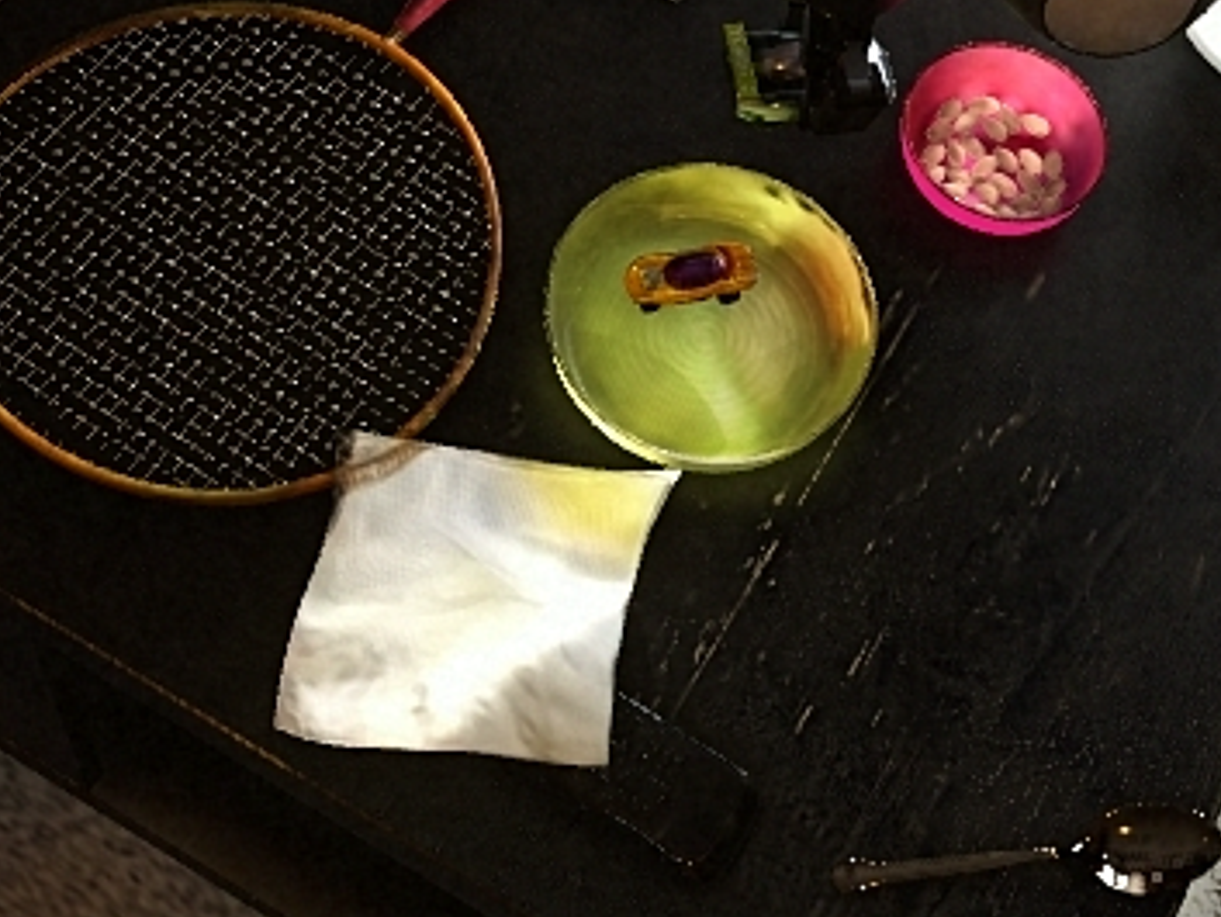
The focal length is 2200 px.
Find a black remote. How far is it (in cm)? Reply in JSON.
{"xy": [696, 807], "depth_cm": 106.0}
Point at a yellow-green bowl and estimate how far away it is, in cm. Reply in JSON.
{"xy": [658, 406], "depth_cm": 118.3}
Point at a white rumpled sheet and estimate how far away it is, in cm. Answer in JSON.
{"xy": [423, 659], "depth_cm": 106.9}
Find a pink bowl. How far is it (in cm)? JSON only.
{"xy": [973, 77], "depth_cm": 131.5}
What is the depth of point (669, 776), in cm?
106.4
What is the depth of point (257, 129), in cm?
123.3
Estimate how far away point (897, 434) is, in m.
1.20
